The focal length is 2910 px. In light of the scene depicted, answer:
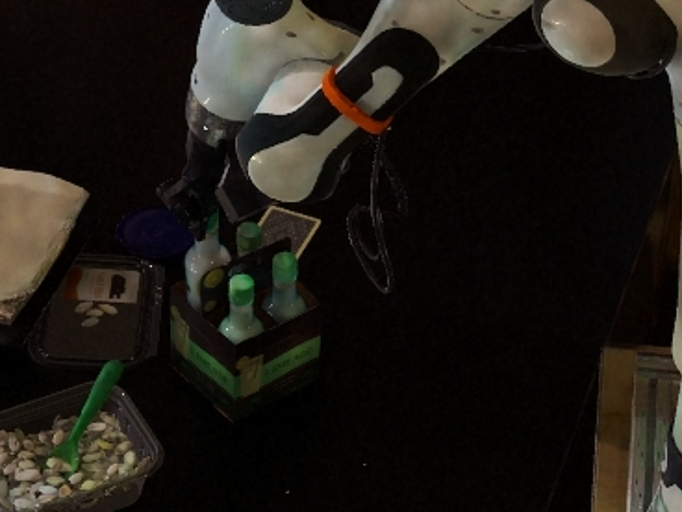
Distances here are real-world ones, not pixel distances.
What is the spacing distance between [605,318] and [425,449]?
284mm

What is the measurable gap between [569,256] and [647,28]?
0.897m

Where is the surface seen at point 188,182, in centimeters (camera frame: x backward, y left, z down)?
(-283.6, 14.9, -7.1)

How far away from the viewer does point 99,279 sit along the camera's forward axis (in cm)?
316.6

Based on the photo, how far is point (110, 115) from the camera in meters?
3.379

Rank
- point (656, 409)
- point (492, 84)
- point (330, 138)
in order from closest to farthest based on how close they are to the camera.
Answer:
point (330, 138) → point (656, 409) → point (492, 84)

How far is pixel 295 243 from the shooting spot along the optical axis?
322.0 cm

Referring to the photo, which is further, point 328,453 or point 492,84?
point 492,84

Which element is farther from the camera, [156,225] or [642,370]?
[156,225]

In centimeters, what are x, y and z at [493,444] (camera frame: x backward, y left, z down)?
(-300.4, -15.8, 19.4)

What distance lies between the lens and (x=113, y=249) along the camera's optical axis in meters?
3.208

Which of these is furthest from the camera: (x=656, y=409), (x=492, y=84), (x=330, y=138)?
(x=492, y=84)

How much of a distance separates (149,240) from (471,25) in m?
0.806

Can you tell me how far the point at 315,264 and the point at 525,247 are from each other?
0.770 ft

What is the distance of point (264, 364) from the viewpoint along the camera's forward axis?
2.986 metres

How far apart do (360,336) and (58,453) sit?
38.3 centimetres

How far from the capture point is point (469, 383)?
306.9 centimetres

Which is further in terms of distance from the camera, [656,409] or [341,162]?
[656,409]

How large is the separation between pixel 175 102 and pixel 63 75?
0.465ft

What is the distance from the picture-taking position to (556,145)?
336.1cm

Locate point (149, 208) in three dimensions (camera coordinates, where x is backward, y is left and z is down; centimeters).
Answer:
(-324.9, 21.5, -5.3)

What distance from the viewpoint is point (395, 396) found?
305.1cm

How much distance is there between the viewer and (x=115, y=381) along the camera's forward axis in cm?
295.2
